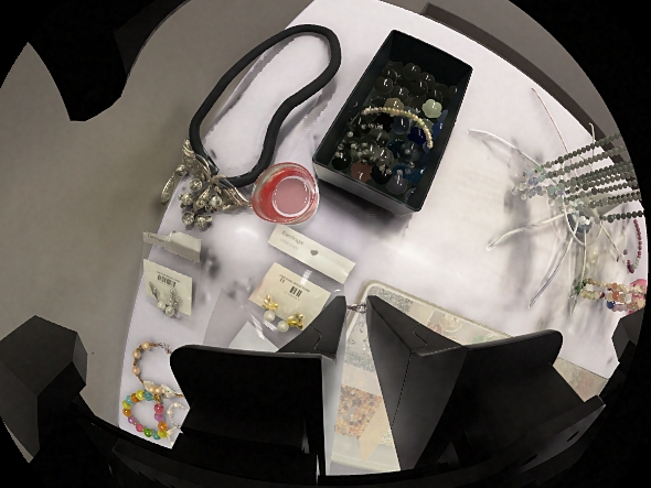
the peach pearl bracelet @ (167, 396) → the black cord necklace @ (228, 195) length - 0.193 meters.
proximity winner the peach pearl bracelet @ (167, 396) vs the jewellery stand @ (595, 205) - The jewellery stand.
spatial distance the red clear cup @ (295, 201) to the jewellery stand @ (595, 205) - 0.208 meters.
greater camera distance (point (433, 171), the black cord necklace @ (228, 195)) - The black cord necklace @ (228, 195).
